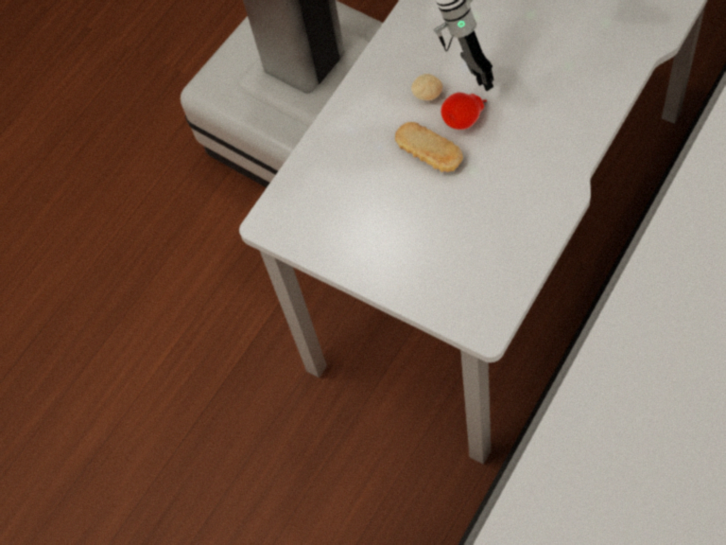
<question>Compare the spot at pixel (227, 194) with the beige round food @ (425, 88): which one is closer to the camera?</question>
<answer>the beige round food @ (425, 88)</answer>
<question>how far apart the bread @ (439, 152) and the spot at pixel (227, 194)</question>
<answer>approximately 1.1 m</answer>
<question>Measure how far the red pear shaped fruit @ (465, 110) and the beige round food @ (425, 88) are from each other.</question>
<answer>approximately 0.1 m</answer>
